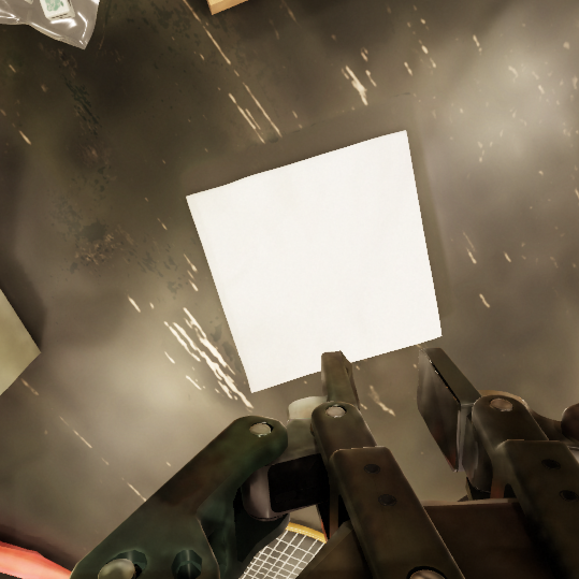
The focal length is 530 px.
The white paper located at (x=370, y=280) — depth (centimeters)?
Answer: 42.5 centimeters.
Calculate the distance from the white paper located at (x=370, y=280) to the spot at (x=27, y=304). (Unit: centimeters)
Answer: 26.7 centimeters.
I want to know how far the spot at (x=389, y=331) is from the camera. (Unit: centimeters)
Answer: 43.7 centimeters.
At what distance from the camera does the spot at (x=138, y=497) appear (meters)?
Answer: 0.455 meters.
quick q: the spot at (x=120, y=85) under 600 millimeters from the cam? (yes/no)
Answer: Yes.
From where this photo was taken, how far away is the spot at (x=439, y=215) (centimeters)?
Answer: 42.0 centimeters.
